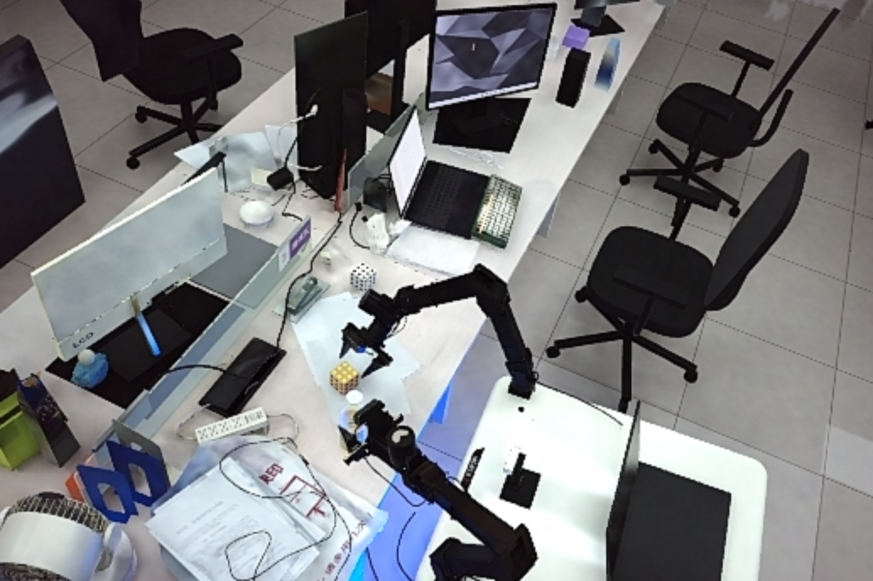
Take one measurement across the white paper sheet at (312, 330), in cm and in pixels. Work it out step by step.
Real size ≈ 13.0 cm
Endpoints: (290, 322), (330, 337)
Apparent size = √((330 - 290)² + (337 - 322)²) = 43 px
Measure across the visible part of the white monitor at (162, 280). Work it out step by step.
Real size ≈ 52.8 cm
Endpoints: (54, 343), (226, 244)
Apparent size = √((226 - 54)² + (343 - 244)²) = 198 px
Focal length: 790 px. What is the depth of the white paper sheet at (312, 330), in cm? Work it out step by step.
Distance from the camera = focal length · real size / apparent size = 790 · 13.0 / 43 = 238.8 cm
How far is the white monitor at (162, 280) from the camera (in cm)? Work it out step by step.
Distance from the camera = focal length · real size / apparent size = 790 · 52.8 / 198 = 210.7 cm
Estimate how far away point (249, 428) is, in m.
2.042
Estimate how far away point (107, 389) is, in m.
2.104
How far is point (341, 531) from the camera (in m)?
1.896
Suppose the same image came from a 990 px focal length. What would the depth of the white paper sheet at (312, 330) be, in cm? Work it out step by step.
Distance from the camera = focal length · real size / apparent size = 990 · 13.0 / 43 = 299.3 cm
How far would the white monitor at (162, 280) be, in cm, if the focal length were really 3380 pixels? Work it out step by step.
Distance from the camera = focal length · real size / apparent size = 3380 · 52.8 / 198 = 901.3 cm
